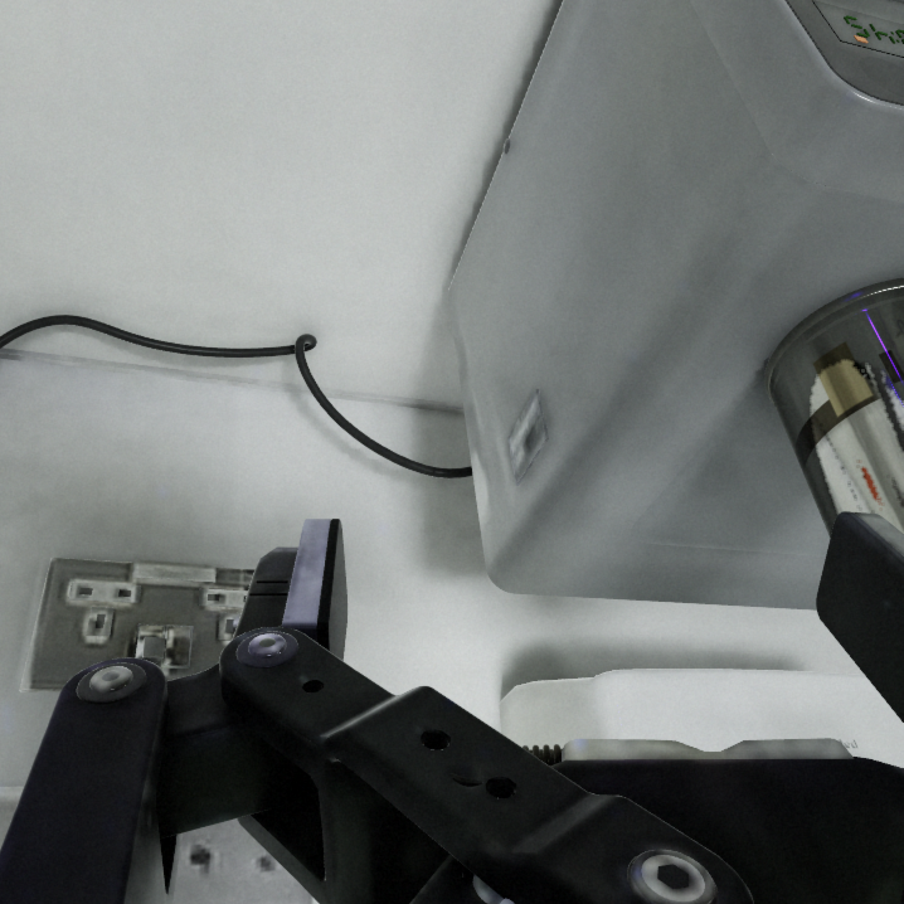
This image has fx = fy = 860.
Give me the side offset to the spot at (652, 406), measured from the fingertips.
6.7 centimeters right
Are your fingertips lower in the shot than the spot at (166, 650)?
no
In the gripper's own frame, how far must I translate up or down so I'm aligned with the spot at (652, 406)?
2.8 centimeters down
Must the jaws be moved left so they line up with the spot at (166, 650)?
yes
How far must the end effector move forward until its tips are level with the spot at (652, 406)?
16.3 centimeters
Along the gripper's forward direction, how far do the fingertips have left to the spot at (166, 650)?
29.1 centimeters
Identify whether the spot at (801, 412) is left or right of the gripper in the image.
right
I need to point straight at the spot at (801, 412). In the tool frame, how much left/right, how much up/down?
10.6 centimeters right; 1.8 centimeters down
